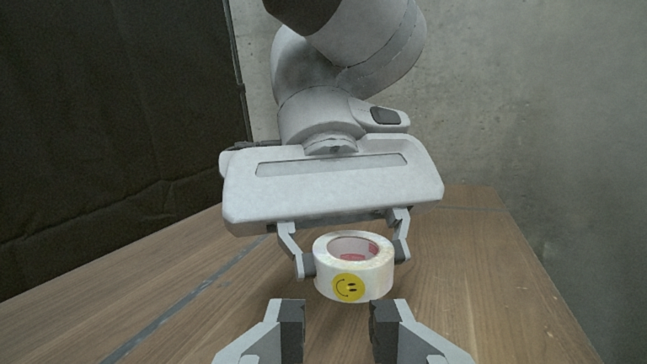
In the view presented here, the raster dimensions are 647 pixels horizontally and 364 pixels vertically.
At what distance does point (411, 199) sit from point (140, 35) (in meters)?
0.717

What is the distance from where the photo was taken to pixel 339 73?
0.290 m

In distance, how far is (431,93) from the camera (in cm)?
86.7

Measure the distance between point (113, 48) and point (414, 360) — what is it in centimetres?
75.0

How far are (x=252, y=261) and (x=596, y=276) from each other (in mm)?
954

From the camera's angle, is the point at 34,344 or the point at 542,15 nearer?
the point at 34,344

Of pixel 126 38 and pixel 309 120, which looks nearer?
pixel 309 120

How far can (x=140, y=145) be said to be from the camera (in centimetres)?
65.0

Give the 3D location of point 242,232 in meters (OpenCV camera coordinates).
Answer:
(-0.068, 0.042, 0.244)

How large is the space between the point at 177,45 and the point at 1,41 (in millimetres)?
364

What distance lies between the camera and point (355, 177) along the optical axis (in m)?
0.265

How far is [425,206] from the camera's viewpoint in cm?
27.6

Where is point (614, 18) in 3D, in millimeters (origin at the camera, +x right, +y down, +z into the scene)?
(686, -386, 691)

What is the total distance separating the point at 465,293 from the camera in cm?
38.7

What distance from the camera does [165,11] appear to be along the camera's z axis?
2.377ft

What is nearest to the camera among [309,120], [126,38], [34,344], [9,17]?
[309,120]

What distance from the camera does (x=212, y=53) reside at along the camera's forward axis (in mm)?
884
